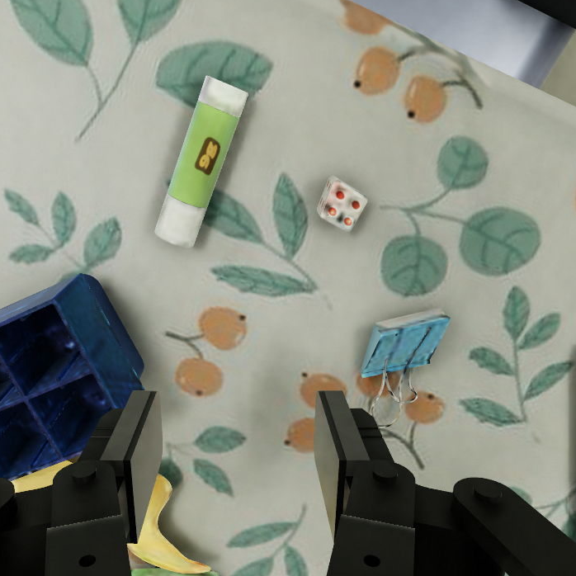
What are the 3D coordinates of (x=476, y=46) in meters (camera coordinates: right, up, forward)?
(0.189, 0.242, 0.601)

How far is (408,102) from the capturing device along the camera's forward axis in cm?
24.0

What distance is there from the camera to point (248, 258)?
25.6cm

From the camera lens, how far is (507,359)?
0.277 metres

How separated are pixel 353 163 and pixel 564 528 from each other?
0.233 m

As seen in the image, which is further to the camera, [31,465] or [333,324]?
[333,324]

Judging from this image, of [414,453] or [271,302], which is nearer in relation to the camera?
[271,302]

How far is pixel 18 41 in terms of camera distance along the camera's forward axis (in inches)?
8.86

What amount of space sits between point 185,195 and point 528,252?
0.508ft

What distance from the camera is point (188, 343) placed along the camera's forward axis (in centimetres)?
26.7

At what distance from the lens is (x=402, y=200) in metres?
0.252

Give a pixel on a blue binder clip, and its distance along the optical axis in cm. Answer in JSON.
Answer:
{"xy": [383, 355], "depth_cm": 26.3}

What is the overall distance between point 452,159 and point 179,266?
12.8 centimetres

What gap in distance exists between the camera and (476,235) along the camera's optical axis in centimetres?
25.8

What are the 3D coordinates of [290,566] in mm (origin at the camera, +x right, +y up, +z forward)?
(1, -161, 312)

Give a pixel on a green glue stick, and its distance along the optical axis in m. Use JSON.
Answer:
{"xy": [213, 146], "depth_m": 0.224}

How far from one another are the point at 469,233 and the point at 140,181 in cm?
14.7

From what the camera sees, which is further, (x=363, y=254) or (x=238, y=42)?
(x=363, y=254)

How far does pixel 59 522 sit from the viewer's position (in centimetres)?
9.3
